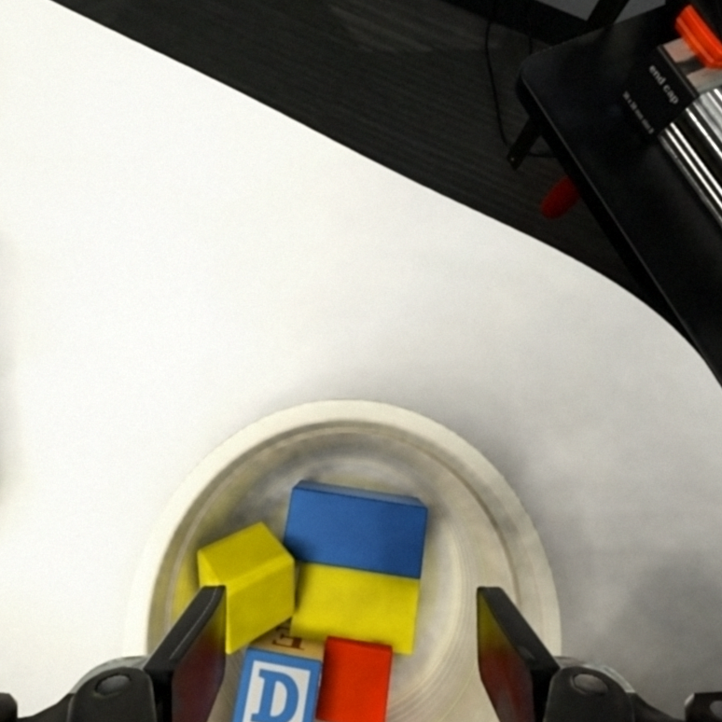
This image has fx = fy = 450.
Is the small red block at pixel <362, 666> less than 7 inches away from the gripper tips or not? Yes.
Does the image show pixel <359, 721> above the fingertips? No.
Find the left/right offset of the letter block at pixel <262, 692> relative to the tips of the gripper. Left by 1.3 inches.
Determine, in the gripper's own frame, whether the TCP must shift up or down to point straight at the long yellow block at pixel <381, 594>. Down.
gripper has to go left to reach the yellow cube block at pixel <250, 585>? Yes.
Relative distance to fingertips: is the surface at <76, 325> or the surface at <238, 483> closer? The surface at <238, 483>.
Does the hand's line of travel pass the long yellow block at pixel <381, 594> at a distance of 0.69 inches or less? No.
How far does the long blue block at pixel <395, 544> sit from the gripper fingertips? About 2.7 inches.
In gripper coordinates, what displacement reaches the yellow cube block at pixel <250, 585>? Left by 1.5 inches; down by 0.5 inches; forward by 1.7 inches.
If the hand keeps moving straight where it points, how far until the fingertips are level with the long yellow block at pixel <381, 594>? About 2.7 inches.
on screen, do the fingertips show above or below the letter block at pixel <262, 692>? Above.
